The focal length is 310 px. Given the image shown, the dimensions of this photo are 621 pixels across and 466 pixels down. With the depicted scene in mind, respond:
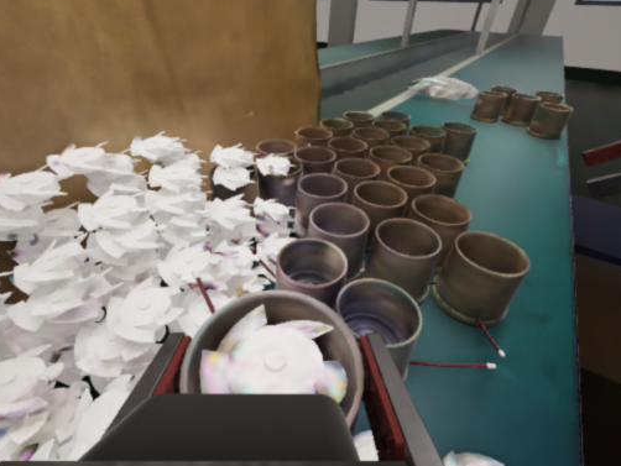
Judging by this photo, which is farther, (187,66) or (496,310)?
(187,66)

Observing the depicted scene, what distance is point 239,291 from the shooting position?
274 mm

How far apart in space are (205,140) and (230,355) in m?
0.356

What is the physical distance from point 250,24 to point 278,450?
0.468 meters

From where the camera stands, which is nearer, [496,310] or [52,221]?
[52,221]

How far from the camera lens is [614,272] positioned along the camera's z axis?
39.06 inches

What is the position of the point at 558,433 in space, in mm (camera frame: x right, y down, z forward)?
(163, 131, 223)

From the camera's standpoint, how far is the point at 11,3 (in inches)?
7.58

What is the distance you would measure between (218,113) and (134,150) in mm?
158

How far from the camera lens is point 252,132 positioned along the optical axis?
1.496 ft

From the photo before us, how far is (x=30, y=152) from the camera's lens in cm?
23.1

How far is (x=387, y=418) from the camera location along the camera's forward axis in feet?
0.266

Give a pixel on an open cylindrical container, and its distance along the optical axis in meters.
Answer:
(480, 292), 0.265 meters

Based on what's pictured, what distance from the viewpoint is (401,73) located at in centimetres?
127.4

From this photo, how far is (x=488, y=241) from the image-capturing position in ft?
0.975

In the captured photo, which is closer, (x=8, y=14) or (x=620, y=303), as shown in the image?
(x=8, y=14)

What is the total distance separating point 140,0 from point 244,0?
0.136 metres

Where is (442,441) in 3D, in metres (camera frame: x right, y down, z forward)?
(0.083, 0.133, 0.213)
